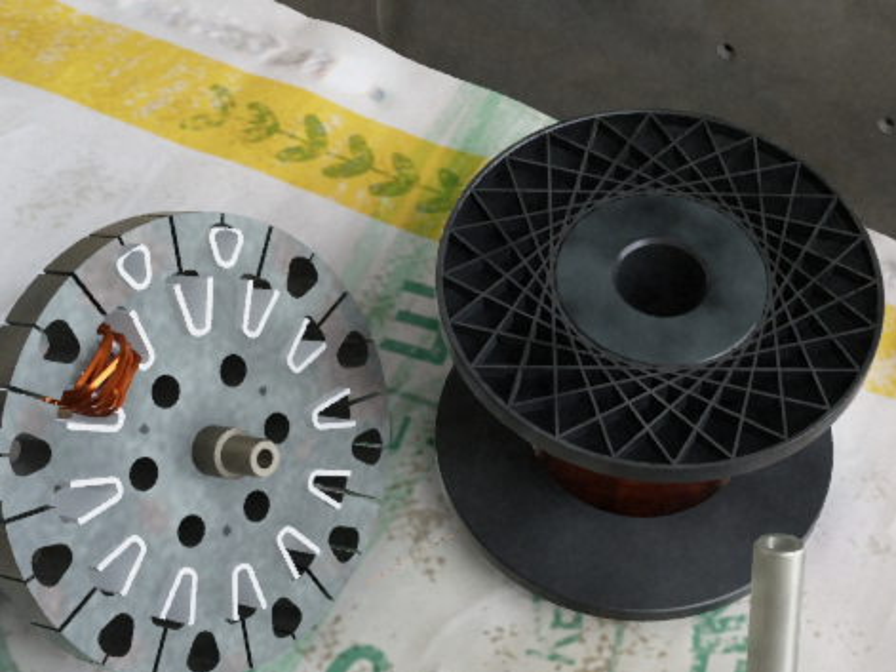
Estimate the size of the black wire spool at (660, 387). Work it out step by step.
Physical size ≈ 14.6 cm
Edges: (660, 108), (660, 620)
Size in the image = 620 - 108 = 512 px
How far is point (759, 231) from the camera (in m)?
0.520
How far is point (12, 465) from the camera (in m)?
0.468
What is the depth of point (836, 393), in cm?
49.9
